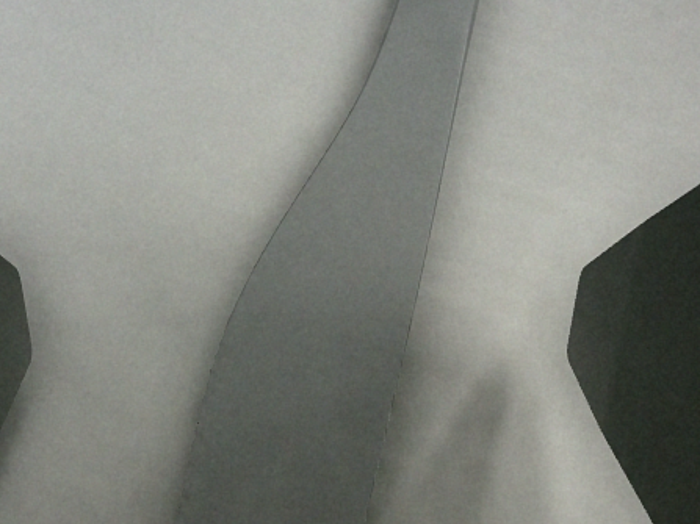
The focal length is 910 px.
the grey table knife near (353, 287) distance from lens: 11.6 centimeters.
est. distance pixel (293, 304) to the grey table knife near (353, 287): 0.8 centimeters.
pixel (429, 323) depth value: 11.9 centimeters.
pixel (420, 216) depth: 12.0 centimeters.
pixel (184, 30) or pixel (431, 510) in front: Pixel (431, 510).
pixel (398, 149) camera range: 12.4 centimeters.
